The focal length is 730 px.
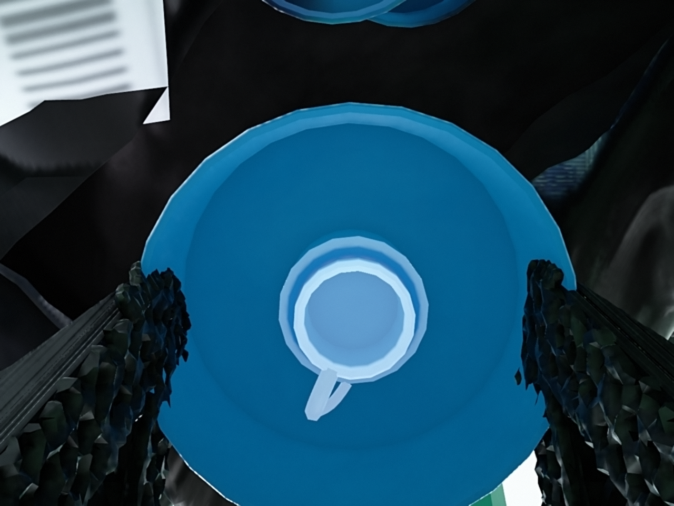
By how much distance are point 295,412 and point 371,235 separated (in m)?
0.032

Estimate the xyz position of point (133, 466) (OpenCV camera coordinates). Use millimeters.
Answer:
(-25, 26, 89)

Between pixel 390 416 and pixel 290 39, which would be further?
pixel 290 39

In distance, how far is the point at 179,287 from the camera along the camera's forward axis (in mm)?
102

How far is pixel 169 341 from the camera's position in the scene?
101 mm

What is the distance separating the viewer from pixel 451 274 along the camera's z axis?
0.379ft

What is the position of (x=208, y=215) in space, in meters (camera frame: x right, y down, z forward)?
(-0.020, -0.006, 0.114)

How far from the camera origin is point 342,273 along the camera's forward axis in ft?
0.348

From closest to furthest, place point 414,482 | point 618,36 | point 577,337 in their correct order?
point 577,337, point 414,482, point 618,36

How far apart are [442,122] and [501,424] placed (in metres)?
0.045

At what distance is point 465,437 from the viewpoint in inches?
4.32

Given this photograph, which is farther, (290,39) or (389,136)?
(290,39)

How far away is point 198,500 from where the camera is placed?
0.195 metres

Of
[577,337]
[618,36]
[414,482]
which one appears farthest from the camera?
[618,36]

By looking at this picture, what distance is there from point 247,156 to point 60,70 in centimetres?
2.8

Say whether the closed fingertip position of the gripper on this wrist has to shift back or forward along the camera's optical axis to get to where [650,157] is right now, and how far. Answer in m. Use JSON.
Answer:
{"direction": "forward", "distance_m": 0.041}

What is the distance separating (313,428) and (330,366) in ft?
0.080

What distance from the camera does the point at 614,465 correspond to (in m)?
0.073

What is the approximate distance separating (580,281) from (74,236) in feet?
0.538

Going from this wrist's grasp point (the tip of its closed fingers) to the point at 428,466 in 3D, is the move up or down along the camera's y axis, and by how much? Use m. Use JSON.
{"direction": "down", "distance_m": 0.024}

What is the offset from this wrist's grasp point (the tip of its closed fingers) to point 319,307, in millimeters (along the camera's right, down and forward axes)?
(-5, 1, 0)

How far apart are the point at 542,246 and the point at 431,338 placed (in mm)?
28

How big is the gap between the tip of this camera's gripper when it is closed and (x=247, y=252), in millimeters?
19

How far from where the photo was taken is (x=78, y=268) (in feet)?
0.793

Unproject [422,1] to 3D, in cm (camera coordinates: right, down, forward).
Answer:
(2.4, -7.1, 20.7)

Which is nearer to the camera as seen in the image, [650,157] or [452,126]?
[452,126]

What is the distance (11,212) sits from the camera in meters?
0.113
